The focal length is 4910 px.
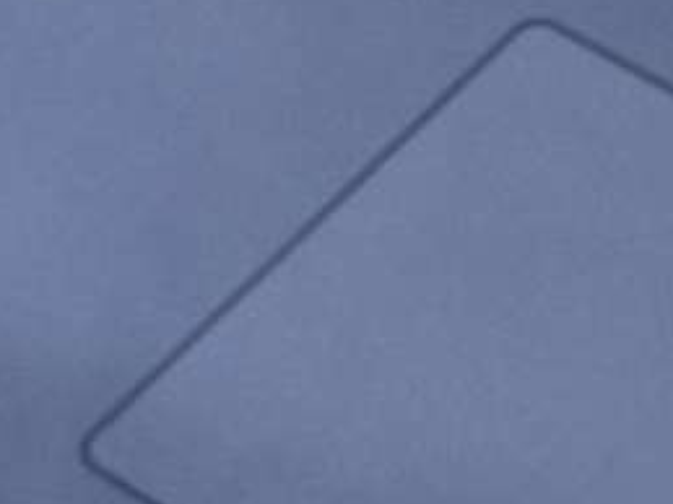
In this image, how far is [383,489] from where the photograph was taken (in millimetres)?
481

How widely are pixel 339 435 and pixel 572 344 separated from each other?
26 mm

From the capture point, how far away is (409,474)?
48.2 centimetres

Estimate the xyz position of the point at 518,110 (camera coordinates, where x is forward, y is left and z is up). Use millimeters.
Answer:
(513, -19, 15)

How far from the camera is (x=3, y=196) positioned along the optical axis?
508 millimetres

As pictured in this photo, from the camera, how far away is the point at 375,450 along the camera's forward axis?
0.484 meters

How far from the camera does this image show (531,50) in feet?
1.700

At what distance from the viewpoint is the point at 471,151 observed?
509 millimetres

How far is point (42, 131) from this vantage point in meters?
0.514

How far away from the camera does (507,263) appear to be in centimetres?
49.9

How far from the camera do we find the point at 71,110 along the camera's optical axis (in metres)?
0.516

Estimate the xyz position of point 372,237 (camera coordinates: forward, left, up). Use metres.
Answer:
(0.502, -0.004, 0.001)

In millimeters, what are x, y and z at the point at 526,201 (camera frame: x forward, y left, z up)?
(504, -19, 5)
